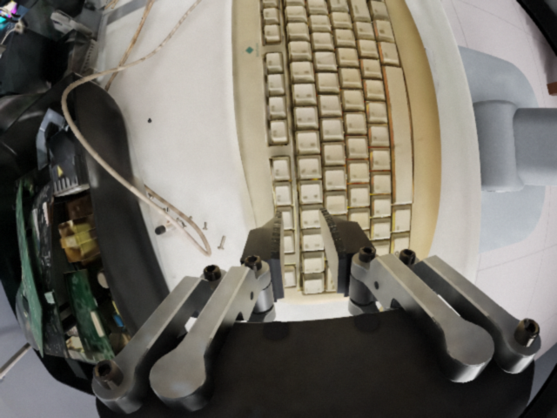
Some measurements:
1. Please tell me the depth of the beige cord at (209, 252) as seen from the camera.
Around 18.7 cm.
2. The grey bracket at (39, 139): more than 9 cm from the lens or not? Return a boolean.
True
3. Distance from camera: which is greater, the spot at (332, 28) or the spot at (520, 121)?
The spot at (520, 121).
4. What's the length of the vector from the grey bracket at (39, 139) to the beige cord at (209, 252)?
Around 19.6 cm.
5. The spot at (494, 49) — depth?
Around 58.7 cm.
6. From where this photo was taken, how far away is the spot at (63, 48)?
Around 16.7 cm.
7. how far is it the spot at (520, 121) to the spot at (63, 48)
Around 77.3 cm.
